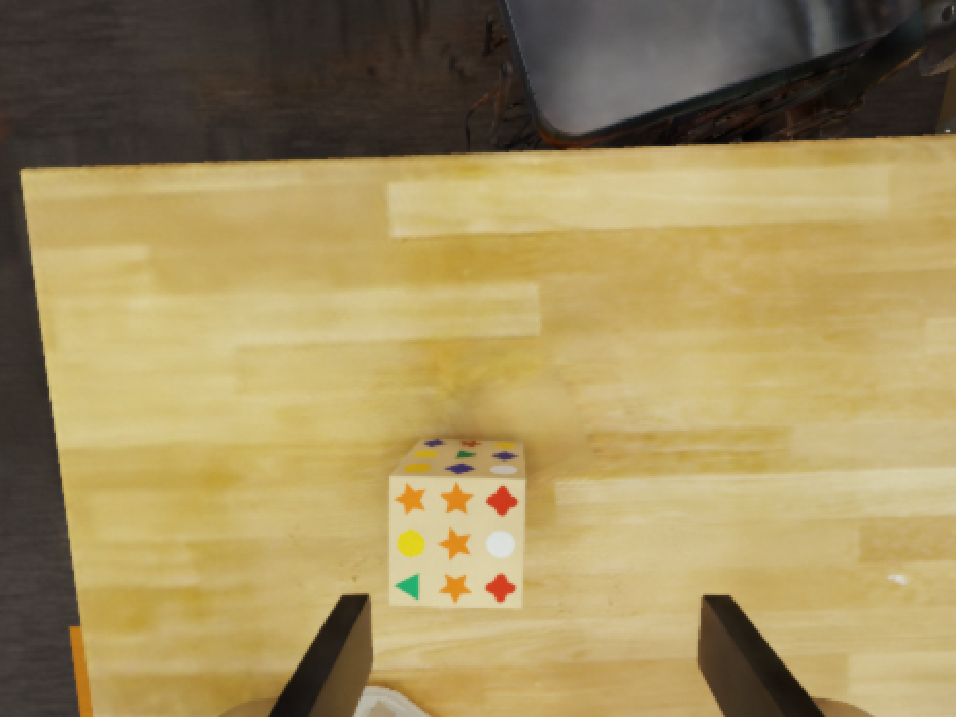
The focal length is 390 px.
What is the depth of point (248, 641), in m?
0.228
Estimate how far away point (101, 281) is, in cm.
21.1
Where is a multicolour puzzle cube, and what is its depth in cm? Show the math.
Location: (476, 559)
Edge pixels: (457, 438), (457, 607)
Size in pixels = 607 - 438 = 169 px
Physical size: about 7.6 cm
Distance from the camera = focal length * physical size / size in pixels = 390 * 7.6 / 169 = 17.5 cm
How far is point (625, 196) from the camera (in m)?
0.206
